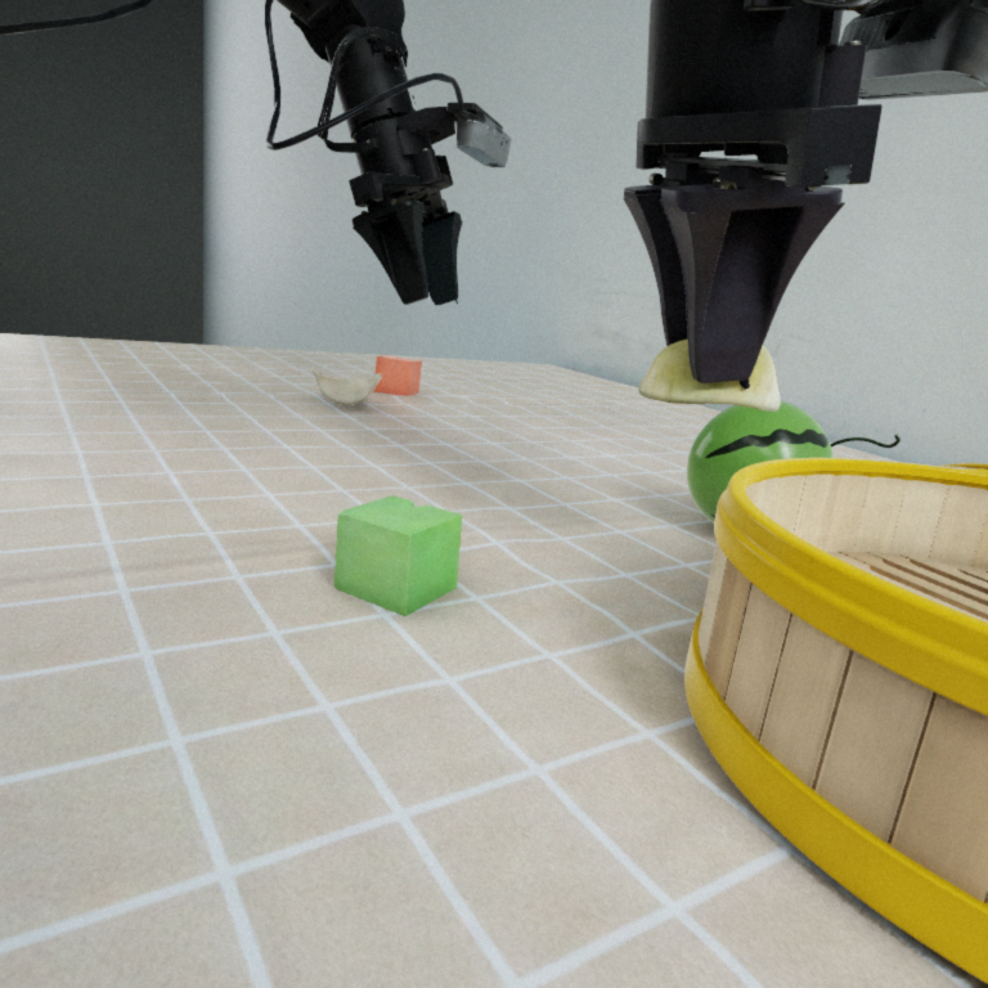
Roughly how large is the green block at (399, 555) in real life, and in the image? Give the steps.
True size ≈ 4.7 cm
Endpoints: (335, 550), (459, 560)
Size in pixels = sqrt((459 - 335)^2 + (560 - 550)^2) = 124 px
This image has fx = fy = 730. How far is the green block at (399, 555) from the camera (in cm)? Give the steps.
Distance from the camera = focal length * true size / size in pixels = 730 * 4.7 / 124 = 27.7 cm
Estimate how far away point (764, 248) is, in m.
0.255
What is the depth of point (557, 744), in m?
0.201
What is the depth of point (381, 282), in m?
1.735
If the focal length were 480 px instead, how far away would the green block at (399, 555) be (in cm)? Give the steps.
Distance from the camera = focal length * true size / size in pixels = 480 * 4.7 / 124 = 18.2 cm
